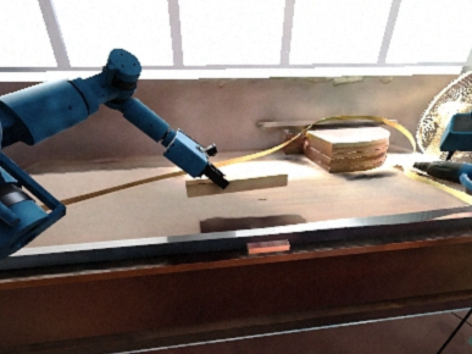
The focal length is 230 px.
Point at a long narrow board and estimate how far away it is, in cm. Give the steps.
Position in the image: (303, 126)
Edges: (256, 126), (382, 121)
Size in pixels = √((382 − 256)² + (126 − 121)²) = 126 px
Real size ≈ 60.6 cm
Distance from the camera = focal length × real size / size in pixels = 230 × 60.6 / 126 = 110.6 cm
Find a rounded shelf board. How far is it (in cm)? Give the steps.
Position in the image: (339, 134)
Edges: (313, 140), (388, 135)
Size in pixels = √((388 − 313)² + (140 − 135)²) = 75 px
Real size ≈ 28.9 cm
Distance from the camera = focal length × real size / size in pixels = 230 × 28.9 / 75 = 88.6 cm
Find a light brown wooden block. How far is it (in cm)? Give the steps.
Position in the image: (275, 181)
Edges: (186, 189), (287, 177)
Size in pixels = √((287 − 186)² + (189 − 177)²) = 102 px
Real size ≈ 25.5 cm
Distance from the camera = focal length × real size / size in pixels = 230 × 25.5 / 102 = 57.5 cm
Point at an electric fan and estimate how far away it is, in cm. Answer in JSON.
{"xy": [432, 130], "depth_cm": 106.4}
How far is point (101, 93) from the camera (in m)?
0.406
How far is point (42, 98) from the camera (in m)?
0.325
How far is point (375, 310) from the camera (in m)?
0.587
